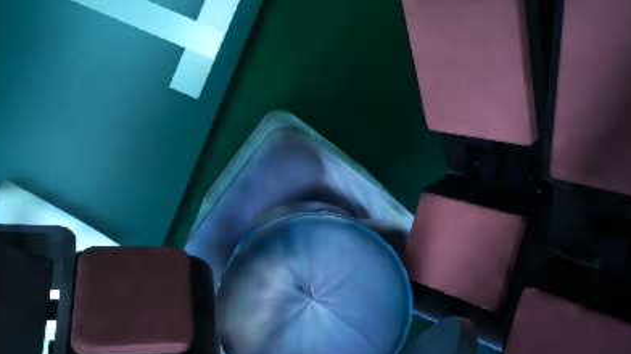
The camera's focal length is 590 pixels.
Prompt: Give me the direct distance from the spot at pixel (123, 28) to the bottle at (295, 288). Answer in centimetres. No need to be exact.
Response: 13

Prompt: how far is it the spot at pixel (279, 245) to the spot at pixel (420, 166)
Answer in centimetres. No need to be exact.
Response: 13

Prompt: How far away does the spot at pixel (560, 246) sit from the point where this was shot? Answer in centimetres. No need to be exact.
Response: 10

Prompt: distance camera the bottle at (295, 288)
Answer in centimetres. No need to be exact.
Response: 12

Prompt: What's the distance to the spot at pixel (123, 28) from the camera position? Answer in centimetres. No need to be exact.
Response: 21

